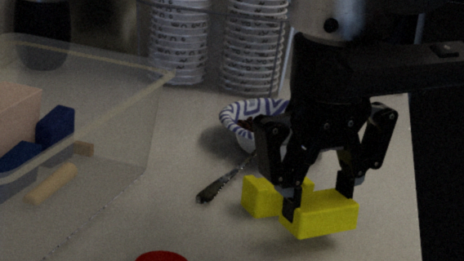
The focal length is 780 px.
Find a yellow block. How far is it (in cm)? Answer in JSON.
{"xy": [332, 212], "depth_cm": 71.0}
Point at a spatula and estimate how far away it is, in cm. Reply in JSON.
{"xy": [211, 191], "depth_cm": 79.4}
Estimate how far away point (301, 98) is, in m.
0.661
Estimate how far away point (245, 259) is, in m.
0.695
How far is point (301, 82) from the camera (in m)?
0.656
